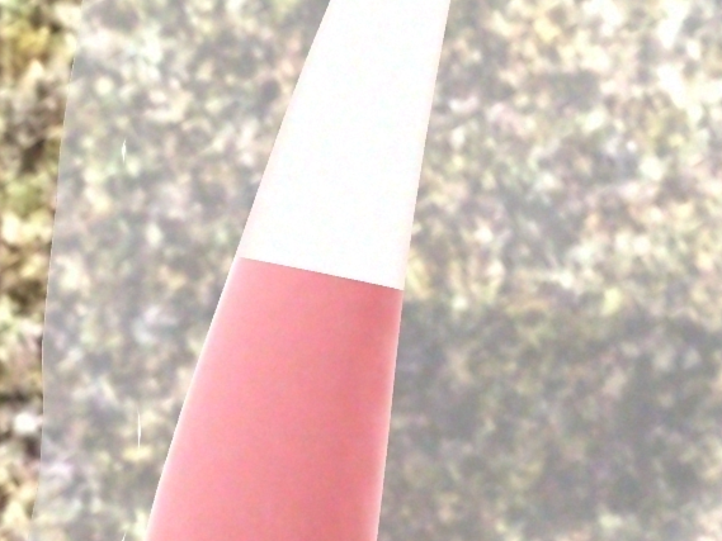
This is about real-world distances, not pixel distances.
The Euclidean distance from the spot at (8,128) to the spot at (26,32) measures 1.3 cm.
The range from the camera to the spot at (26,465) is 12.8 cm.
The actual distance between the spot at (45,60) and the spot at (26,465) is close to 5.3 cm.
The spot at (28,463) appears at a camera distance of 12.8 cm.
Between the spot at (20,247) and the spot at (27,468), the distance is 2.9 cm.
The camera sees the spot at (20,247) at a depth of 12.8 cm.
